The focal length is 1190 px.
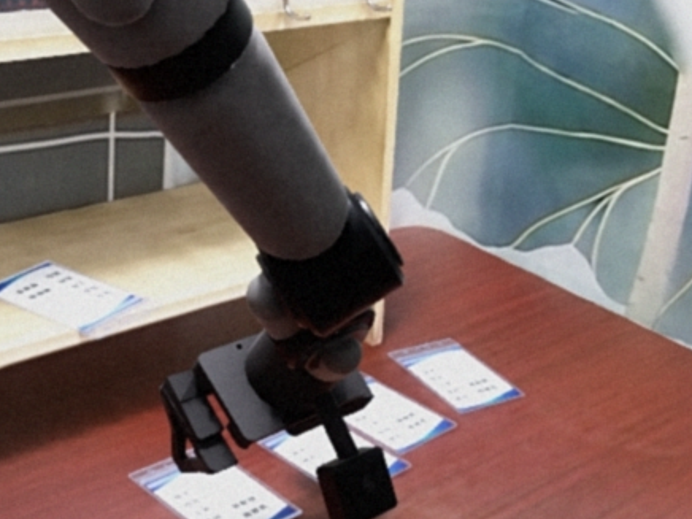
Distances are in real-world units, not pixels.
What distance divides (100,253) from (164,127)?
495 millimetres

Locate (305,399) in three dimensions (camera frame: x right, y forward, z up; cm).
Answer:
(-2.5, 74.9, -8.8)

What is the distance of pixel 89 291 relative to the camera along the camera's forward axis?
3.094 feet

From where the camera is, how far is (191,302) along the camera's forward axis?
94.9cm

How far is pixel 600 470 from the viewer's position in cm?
92.7

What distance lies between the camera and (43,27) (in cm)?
80.1

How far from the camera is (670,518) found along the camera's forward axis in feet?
2.86

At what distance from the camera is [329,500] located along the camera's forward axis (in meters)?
0.74

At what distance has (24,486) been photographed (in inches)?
34.80

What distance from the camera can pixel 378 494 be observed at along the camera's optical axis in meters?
0.74

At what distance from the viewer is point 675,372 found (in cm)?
108.3

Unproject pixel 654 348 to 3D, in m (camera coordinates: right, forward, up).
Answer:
(0.298, 1.125, -0.085)

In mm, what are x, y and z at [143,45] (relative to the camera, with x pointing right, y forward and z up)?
(-77, 486, 83)
